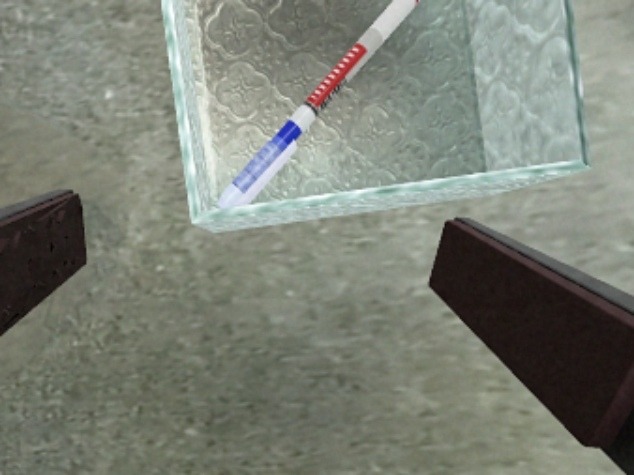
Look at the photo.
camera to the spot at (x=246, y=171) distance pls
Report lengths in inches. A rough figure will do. Approximately 7in.
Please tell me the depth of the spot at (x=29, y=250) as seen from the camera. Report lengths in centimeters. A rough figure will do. Roughly 6cm.
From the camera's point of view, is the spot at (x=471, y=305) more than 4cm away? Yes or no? yes
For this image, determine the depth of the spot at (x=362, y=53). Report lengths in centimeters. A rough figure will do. 19cm from the camera.
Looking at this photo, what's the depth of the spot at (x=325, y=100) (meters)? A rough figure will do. Somewhere near 0.19m.
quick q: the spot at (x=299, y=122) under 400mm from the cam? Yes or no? yes
